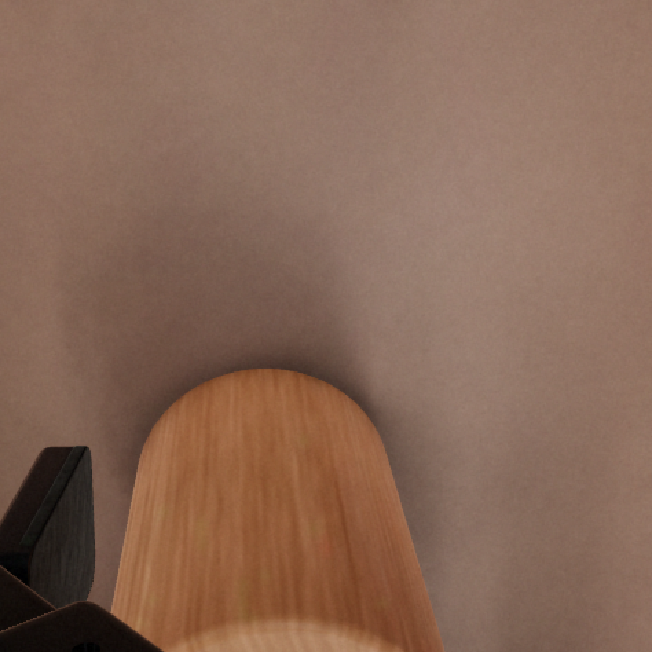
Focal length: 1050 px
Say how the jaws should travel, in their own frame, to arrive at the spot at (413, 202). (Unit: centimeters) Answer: right 2.2 centimeters, up 2.3 centimeters and forward 14.8 centimeters
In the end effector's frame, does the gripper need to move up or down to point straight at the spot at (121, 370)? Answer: down
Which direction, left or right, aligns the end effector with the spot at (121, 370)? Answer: left
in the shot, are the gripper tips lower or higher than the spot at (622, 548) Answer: higher
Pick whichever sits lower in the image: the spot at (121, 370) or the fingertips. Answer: the fingertips
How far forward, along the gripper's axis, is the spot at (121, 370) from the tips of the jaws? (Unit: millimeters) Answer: approximately 149 millimeters
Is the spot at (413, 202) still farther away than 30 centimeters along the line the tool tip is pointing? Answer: no
